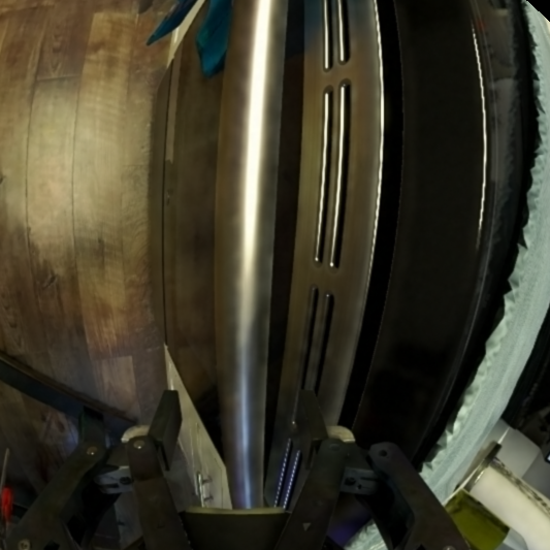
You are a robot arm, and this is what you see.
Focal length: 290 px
Judging by eye, the spot at pixel 406,311 is 11.9 cm from the camera.
The depth at the light blue towel @ 489,394 is 14.9 cm.
Measured from the camera, the paper towel holder @ 493,457 is 37.4 cm away.
Judging by eye, the olive oil bottle @ 486,535 is 23.8 cm from the camera.
From the camera, the spot at pixel 237,331 is more distant than the spot at pixel 444,130 by 3.7 cm.
The distance from the camera to the spot at pixel 112,300 is 84.7 cm.
The range from the camera to the spot at pixel 134,385 is 93.6 cm.
